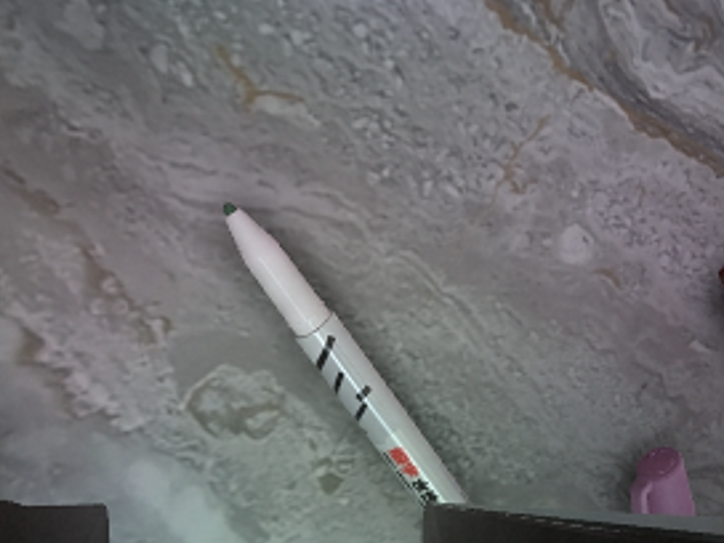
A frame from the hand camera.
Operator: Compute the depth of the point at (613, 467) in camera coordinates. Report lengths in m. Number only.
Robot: 0.182
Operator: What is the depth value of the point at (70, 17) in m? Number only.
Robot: 0.123
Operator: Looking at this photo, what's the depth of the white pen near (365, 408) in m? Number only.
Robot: 0.141
